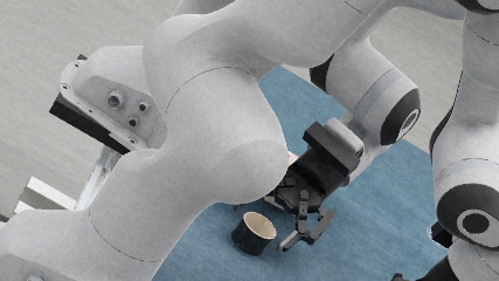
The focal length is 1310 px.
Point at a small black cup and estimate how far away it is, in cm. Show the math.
Pixel: (255, 238)
Edges: (238, 222), (268, 245)
Size in the image = sqrt((268 - 238)^2 + (245 - 222)^2) = 38 px
Real size ≈ 5.6 cm
Depth = focal length * real size / size in the image = 1310 * 5.6 / 38 = 193.1 cm
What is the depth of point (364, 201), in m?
2.273
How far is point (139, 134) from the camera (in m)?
1.987
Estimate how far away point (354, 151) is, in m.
1.948
